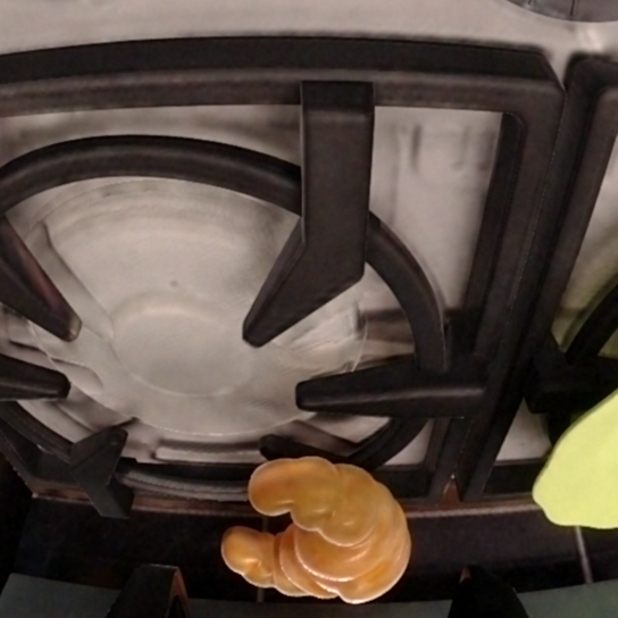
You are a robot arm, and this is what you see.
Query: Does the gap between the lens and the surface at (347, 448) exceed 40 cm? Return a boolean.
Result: False
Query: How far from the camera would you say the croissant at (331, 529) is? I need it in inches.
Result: 5 in
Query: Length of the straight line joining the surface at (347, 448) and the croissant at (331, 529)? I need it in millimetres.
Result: 43 mm
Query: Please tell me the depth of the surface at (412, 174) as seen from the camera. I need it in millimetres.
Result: 102 mm
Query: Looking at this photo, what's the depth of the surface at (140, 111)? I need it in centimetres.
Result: 9 cm
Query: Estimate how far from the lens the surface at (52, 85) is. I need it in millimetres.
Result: 79 mm
